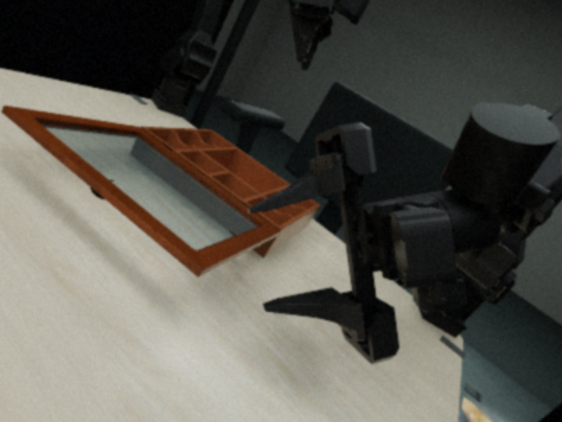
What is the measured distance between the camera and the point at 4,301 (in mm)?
251

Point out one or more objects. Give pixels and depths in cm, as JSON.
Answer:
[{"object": "brown wooden compartment box", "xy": [146, 184], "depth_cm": 37.6}]

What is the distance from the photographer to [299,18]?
21.97 inches

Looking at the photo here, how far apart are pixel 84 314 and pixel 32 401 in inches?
2.92

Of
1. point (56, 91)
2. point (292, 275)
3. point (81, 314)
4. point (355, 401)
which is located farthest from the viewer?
point (56, 91)

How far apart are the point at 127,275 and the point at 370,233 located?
8.79 inches

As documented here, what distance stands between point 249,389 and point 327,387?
88 millimetres

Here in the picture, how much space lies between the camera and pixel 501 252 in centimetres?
51.7

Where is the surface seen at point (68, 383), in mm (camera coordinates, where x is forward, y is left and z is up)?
(230, 136, -110)

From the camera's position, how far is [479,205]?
294 mm

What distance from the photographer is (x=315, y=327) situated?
421 mm

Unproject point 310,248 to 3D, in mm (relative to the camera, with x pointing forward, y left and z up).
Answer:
(601, -48, -61)

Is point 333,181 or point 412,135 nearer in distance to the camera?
point 333,181

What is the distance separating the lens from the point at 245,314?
0.378 m

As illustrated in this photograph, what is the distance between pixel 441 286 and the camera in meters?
0.238

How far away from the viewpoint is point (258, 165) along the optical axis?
2.216 ft

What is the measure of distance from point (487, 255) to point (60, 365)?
0.528 meters

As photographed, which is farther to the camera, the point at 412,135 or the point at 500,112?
the point at 412,135
